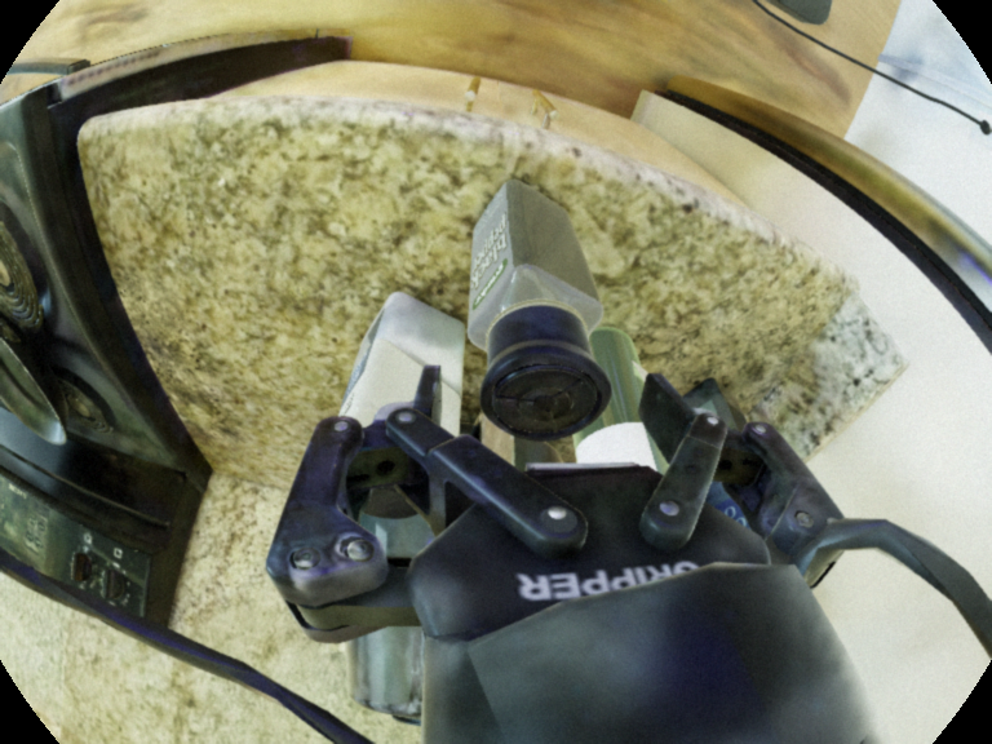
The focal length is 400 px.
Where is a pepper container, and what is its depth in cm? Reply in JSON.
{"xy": [514, 300], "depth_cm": 17.3}
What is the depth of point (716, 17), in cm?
67.1
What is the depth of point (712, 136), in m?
0.589
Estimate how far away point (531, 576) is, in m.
0.067
